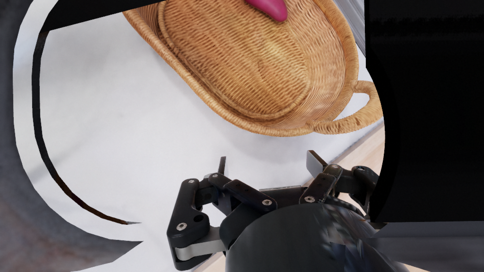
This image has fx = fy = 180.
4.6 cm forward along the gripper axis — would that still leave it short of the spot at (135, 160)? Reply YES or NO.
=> NO
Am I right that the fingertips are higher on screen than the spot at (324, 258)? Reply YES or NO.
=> YES
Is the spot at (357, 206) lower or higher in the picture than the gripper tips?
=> lower
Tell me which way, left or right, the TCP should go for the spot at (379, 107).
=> right
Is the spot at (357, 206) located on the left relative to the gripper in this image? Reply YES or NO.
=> NO
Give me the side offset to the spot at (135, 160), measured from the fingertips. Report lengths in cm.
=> left 16.8 cm
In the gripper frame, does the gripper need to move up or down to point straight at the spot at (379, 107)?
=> up
